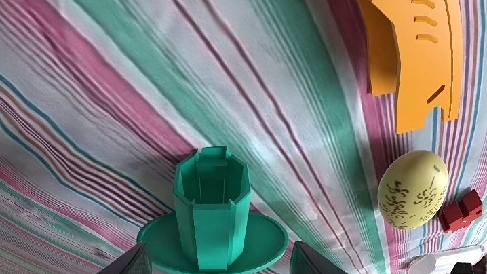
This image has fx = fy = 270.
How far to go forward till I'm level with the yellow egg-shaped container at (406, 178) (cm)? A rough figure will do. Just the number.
2
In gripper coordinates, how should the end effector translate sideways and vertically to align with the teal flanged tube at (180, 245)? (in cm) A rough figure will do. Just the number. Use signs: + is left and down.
(2, 3)
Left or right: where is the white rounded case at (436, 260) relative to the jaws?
right
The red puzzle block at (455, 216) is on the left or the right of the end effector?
right
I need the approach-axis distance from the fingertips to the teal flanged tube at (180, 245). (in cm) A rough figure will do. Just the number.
4
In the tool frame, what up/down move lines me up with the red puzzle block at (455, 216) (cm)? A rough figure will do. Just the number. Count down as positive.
4
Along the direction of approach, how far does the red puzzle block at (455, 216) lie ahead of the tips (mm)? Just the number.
59
